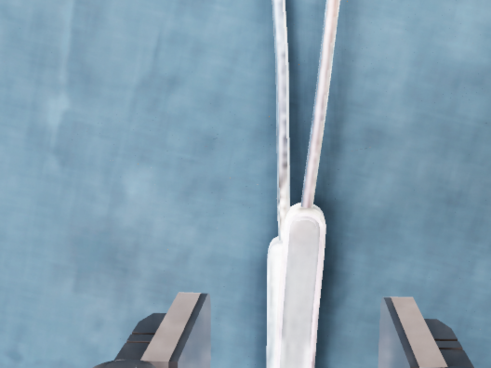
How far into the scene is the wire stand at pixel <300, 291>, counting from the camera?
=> It's about 20.7 centimeters away.
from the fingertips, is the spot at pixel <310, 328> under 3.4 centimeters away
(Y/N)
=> N.
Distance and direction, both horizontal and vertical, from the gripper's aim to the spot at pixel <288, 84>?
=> Needs 0.3 centimeters to the left and 5.5 centimeters up to point at the spot at pixel <288, 84>.
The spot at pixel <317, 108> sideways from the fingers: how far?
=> Looks like 0.6 centimeters to the right.
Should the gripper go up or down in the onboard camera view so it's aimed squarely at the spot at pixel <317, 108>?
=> Shift up.
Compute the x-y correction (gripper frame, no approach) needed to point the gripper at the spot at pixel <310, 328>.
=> In the tool frame, pointing the fingers straight at the spot at pixel <310, 328> calls for a shift of 0.4 centimeters to the right and 2.1 centimeters down.
